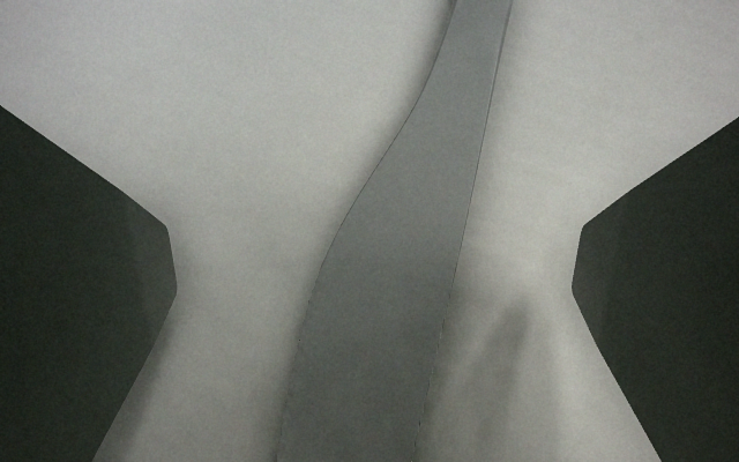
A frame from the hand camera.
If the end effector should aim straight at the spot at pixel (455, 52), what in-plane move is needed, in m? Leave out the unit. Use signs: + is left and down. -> [-0.02, -0.02]
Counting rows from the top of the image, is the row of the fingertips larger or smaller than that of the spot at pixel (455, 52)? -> Larger.
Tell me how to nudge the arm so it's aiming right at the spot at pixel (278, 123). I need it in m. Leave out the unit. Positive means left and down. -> [0.02, -0.01]
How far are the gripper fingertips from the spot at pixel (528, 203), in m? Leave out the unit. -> 0.04
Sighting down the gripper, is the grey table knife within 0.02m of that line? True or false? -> True.
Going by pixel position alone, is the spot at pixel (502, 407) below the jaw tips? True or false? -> True.
